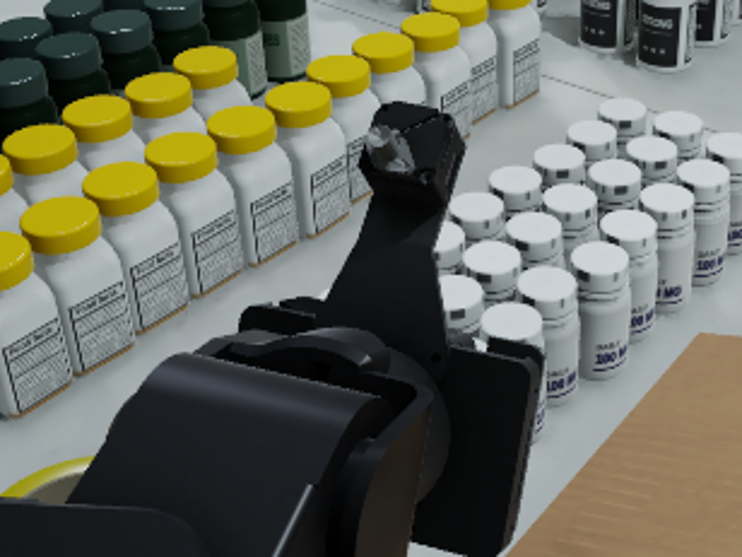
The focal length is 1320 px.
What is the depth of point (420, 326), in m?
0.422
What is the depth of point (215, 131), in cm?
85.1
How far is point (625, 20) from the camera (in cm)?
115.6
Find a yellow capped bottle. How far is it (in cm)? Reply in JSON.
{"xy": [324, 206], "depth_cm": 91.6}
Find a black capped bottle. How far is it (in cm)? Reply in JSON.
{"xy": [610, 18], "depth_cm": 115.0}
